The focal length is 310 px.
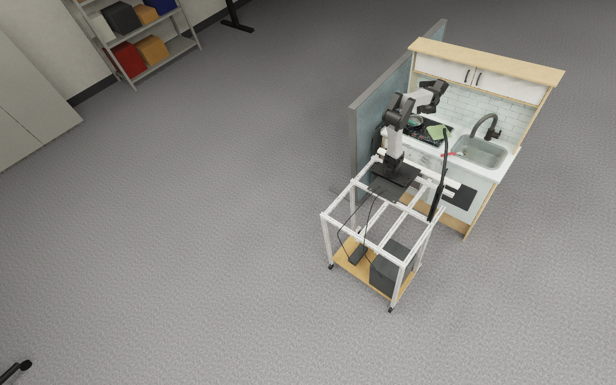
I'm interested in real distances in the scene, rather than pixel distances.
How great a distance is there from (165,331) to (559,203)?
269.4cm

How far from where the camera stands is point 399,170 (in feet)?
5.253

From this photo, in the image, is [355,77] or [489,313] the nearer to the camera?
[489,313]

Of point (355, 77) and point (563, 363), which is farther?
point (355, 77)

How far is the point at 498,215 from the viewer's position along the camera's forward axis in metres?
2.076

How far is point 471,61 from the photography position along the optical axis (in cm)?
137.4

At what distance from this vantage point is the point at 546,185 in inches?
85.12

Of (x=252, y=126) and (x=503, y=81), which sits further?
(x=252, y=126)

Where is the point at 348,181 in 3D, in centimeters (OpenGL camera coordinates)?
(31.4, 8.3, -242.1)

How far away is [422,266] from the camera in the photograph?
6.373 feet

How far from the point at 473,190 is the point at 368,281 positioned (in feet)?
2.550

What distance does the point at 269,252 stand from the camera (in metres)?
2.145

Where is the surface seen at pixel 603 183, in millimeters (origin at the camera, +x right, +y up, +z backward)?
(2022, 60, -2110)

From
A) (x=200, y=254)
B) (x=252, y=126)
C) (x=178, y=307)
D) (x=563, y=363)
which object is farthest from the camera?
(x=252, y=126)

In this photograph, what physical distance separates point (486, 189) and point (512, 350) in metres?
0.857

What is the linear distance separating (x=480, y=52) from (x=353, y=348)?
163.1 centimetres

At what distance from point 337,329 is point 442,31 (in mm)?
1994

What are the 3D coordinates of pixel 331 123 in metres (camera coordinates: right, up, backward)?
(0.220, 0.643, -2.856)

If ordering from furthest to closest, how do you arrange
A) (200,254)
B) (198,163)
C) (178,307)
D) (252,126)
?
(252,126) > (198,163) > (200,254) > (178,307)

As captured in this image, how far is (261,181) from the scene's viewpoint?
2.547 meters

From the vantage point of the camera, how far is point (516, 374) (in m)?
1.550

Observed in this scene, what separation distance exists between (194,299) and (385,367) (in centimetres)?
123.6

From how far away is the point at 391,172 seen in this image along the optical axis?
4.979ft
